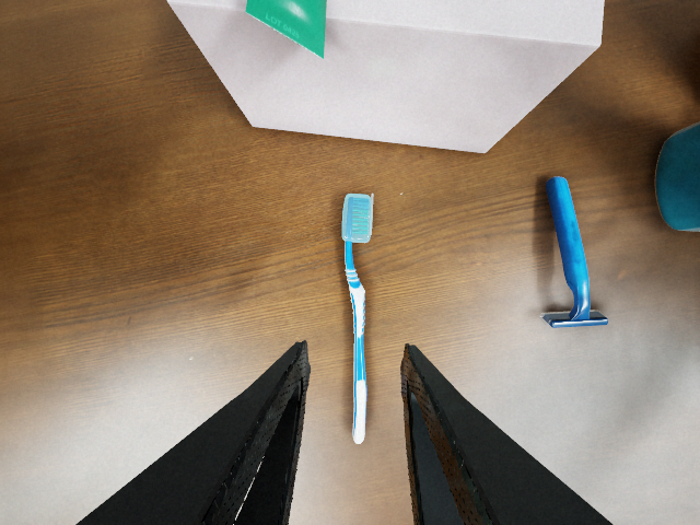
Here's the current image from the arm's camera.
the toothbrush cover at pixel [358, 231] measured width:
22 millimetres
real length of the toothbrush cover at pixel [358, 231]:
36 millimetres
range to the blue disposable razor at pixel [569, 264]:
176 millimetres
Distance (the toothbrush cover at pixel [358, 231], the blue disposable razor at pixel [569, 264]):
154 millimetres
